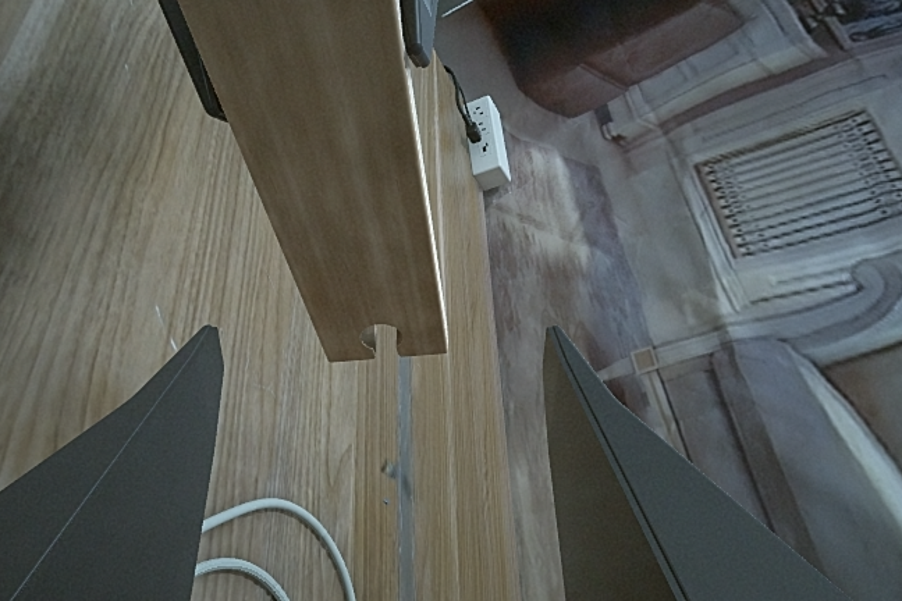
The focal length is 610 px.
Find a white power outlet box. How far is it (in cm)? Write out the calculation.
Position in the image: (486, 162)
Edges: (477, 99), (493, 187)
Size in pixels = √((493 - 477)² + (187 - 99)²) = 89 px
Physical size ≈ 14.5 cm
Distance = focal length × physical size / size in pixels = 610 × 14.5 / 89 = 99.4 cm
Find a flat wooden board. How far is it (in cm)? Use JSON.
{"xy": [333, 217], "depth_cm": 14.9}
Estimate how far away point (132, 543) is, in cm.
10.0
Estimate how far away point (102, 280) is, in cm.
27.1
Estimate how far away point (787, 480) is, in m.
0.563
